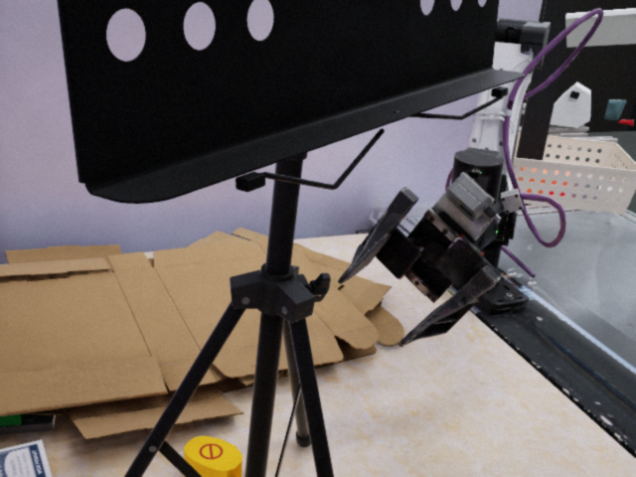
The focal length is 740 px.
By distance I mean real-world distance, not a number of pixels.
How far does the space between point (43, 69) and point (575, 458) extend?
3.025 ft

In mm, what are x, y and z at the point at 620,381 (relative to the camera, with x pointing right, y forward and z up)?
(397, 972, -187)

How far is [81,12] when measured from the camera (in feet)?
0.96

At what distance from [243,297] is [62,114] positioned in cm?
75.7

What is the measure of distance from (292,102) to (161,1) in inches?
4.26

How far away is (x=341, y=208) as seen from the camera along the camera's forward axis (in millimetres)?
1427

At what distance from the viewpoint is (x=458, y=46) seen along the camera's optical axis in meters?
0.55

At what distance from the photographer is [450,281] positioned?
0.85m

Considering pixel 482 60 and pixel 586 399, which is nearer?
pixel 482 60

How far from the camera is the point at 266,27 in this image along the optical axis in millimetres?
1231

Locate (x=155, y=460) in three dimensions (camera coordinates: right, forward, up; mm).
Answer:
(-171, 778, -234)

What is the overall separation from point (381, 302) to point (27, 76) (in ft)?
2.09

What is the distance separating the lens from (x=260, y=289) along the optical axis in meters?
0.54

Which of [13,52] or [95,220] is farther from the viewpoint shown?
[95,220]

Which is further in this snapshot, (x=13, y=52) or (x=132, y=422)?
(x=13, y=52)

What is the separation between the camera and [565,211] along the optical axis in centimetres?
160.7

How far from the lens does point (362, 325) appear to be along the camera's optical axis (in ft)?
3.33
